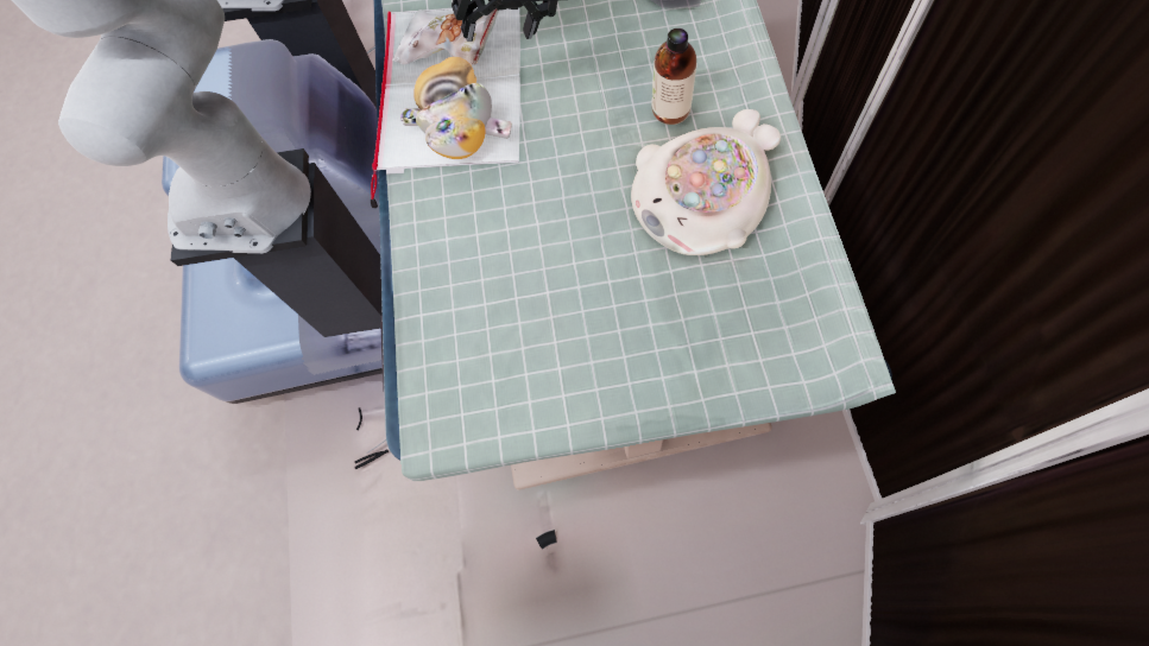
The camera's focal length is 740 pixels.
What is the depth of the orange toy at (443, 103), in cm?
116.8
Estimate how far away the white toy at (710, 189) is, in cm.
112.0
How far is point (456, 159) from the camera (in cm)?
122.5
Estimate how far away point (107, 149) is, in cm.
82.7
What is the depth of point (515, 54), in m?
1.318
